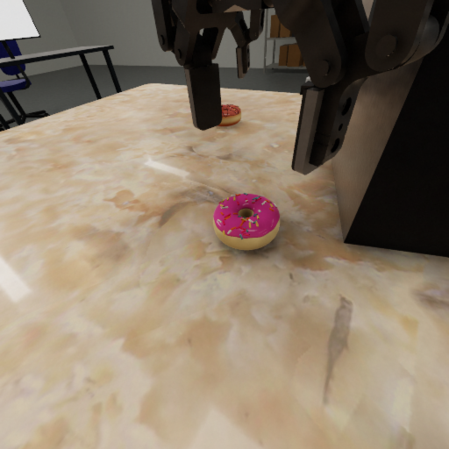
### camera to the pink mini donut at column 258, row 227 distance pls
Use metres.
0.164 metres

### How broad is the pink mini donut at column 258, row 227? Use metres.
0.052 metres

